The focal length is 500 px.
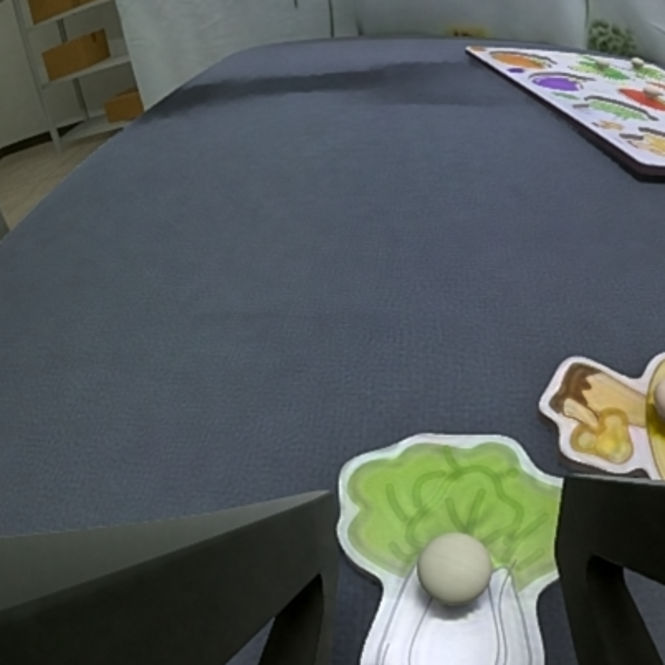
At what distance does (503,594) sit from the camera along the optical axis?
0.263 ft

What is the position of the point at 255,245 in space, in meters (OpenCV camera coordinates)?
(-0.029, -0.033, 0.187)

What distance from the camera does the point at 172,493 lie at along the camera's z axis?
11.1cm

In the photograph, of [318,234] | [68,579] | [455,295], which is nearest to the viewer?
[68,579]

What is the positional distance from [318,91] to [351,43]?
0.733 feet

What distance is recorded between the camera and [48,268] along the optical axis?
0.674 ft

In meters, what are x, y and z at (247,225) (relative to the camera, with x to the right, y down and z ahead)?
(-0.035, -0.044, 0.200)

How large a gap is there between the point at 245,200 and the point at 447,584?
0.606 feet

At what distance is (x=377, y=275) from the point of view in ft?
0.537

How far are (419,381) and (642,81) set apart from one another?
42.2cm

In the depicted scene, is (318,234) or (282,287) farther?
(318,234)

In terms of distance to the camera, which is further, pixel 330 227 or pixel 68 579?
pixel 330 227

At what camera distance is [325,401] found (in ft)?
0.415

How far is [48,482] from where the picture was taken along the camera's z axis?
0.389ft

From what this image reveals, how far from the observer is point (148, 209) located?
0.753 feet

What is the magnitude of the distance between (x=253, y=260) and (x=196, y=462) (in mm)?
85

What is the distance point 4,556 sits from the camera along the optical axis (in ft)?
0.068

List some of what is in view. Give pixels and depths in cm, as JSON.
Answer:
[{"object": "white vegetable puzzle board", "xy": [578, 95], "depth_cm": 30.2}]
